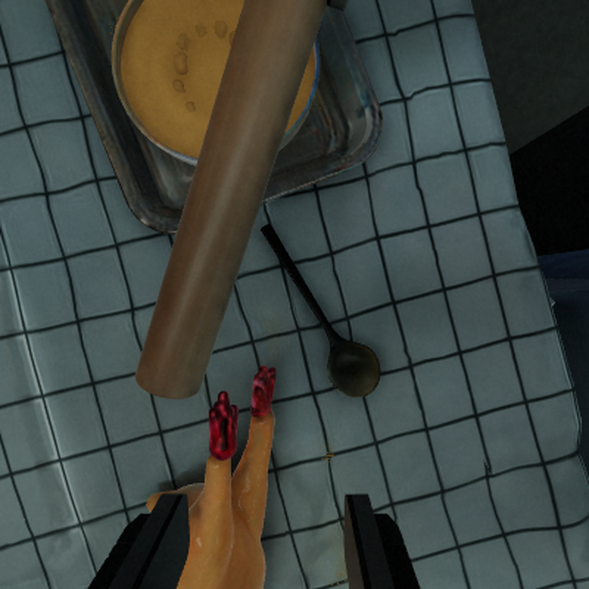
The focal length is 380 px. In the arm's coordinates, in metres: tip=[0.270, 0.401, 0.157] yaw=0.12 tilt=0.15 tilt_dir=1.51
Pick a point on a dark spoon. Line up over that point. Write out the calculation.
Dark spoon: at (355, 364)
Where the gripper would land: (280, 389)
Offset right in the image ≈ 0.054 m
Offset up in the image ≈ 0.019 m
Image right, in the arm's axes = (cos(yaw), sin(yaw)) = (cos(0.12), sin(0.12)) = (0.993, 0.120)
Image up, in the arm's axes = (-sin(yaw), cos(yaw)) = (-0.120, 0.993)
Move = offset right × image right + offset up × image up = 0.054 × (0.993, 0.120) + 0.019 × (-0.120, 0.993) = (0.051, 0.025) m
Goal = tip + move = (0.270, 0.401) + (0.051, 0.025) = (0.321, 0.426) m
Length of the move = √(0.051² + 0.025²) = 0.057 m
Already lined up (within 0.02 m)? 0.057 ≥ 0.02, so no
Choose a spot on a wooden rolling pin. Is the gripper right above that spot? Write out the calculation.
Wooden rolling pin: at (223, 212)
Where the gripper would land: (280, 389)
Offset right in the image ≈ -0.017 m
Offset up in the image ≈ 0.099 m
Image right, in the arm's axes = (cos(yaw), sin(yaw)) = (cos(0.12), sin(0.12)) = (0.993, 0.120)
Image up, in the arm's axes = (-sin(yaw), cos(yaw)) = (-0.120, 0.993)
Move = offset right × image right + offset up × image up = -0.017 × (0.993, 0.120) + 0.099 × (-0.120, 0.993) = (-0.029, 0.096) m
Goal = tip + move = (0.270, 0.401) + (-0.029, 0.096) = (0.241, 0.497) m
Length of the move = √((-0.029)² + 0.096²) = 0.100 m
Lined up (within 0.02 m)? 0.100 ≥ 0.02, so no
